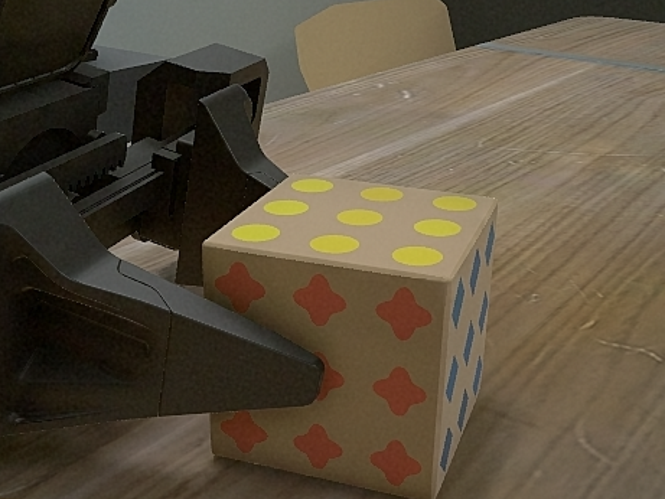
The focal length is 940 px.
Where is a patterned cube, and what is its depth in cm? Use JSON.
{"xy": [371, 257], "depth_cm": 20.0}
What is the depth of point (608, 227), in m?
0.383
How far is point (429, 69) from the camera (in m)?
0.667
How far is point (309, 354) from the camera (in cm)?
20.7
